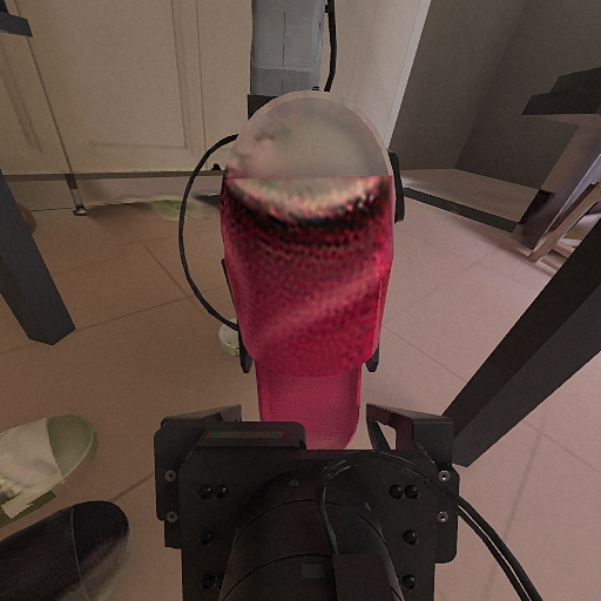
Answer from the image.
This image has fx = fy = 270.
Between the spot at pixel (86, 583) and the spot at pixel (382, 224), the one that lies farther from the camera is the spot at pixel (86, 583).
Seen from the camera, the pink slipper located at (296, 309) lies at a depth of 125 millimetres.
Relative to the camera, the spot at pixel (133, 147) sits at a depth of 793 millimetres.
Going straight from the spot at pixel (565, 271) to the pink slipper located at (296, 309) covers 254 millimetres.
